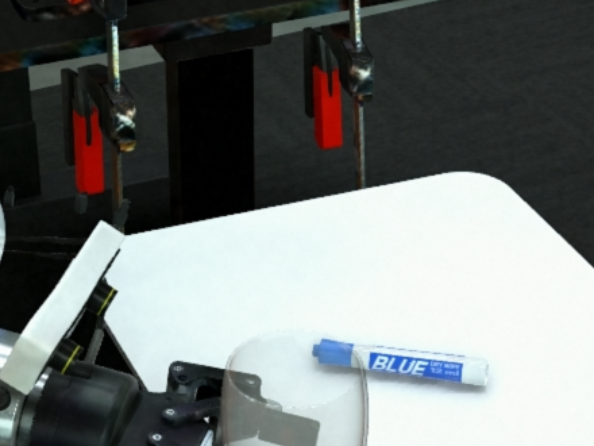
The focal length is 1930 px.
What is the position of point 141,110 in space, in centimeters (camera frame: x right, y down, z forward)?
(-24.1, -17.5, 300.0)

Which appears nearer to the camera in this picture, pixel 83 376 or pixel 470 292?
pixel 83 376

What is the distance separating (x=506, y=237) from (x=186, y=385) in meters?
0.36

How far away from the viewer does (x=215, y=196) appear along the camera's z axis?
5.647 ft

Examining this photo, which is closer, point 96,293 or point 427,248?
point 96,293

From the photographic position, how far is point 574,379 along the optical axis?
51.88 inches

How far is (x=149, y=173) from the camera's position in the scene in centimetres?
264.5

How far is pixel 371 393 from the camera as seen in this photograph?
1.30 m

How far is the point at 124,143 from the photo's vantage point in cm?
152.5

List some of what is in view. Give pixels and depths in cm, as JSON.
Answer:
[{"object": "clear cup", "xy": [286, 414], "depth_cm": 109.8}, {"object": "marker", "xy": [424, 366], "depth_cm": 130.8}]

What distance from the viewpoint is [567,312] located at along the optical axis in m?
1.39

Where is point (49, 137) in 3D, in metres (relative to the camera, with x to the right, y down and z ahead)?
(-0.374, -0.129, 2.925)

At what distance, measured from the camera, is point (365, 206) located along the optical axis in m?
1.52

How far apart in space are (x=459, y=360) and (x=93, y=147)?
0.45 m

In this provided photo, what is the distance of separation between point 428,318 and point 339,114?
1.167ft

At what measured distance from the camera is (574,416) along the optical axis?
1281 millimetres

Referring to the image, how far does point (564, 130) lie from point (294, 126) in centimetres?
41.3

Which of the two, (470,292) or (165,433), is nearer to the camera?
(165,433)
